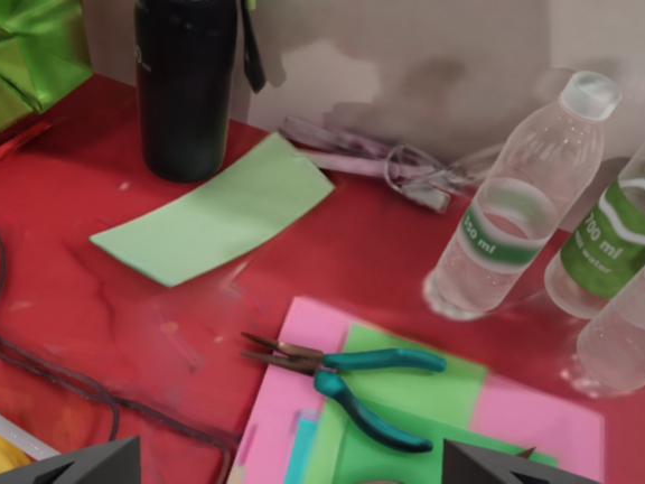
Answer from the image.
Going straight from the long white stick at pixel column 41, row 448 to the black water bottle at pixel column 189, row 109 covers 0.300 m.
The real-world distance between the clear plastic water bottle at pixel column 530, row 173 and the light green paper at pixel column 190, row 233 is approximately 0.275 m.
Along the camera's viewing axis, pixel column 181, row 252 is 0.500 m out.
